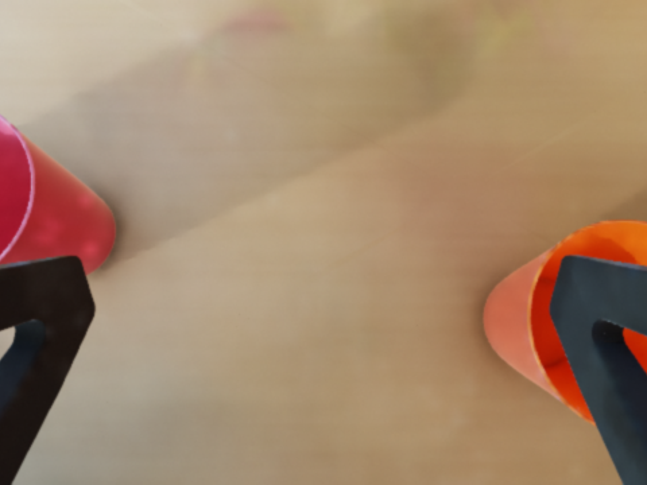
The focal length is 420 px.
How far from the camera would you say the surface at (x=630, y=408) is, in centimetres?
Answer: 6.6 centimetres
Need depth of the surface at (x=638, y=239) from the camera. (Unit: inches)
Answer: 6.3 inches
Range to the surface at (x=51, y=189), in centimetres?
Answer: 17.3 centimetres
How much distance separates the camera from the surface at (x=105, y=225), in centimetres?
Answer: 22.5 centimetres
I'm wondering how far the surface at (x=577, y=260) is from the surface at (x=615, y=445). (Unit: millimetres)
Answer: 32 millimetres
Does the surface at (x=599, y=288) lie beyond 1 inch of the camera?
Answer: yep
